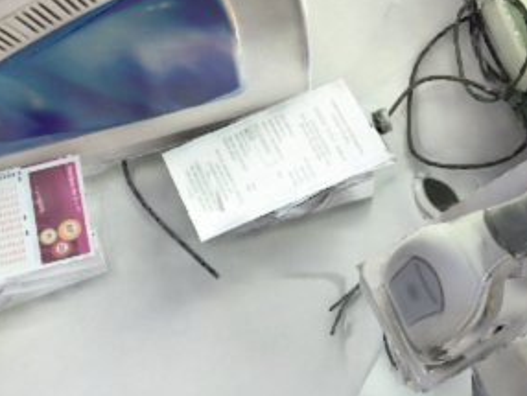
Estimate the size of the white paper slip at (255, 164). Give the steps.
True span ≈ 15.4 cm
Opposite edges: (182, 197), (364, 117)
Span in pixels = √((364 - 182)² + (197 - 117)²) = 199 px
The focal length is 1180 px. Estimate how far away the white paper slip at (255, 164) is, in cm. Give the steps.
Depth = focal length × true span / span in pixels = 1180 × 15.4 / 199 = 91.3 cm
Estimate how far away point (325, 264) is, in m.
0.918
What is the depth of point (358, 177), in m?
0.920
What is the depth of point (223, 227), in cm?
87.3
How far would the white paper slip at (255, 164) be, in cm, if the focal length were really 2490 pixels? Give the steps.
Depth = focal length × true span / span in pixels = 2490 × 15.4 / 199 = 192.7 cm
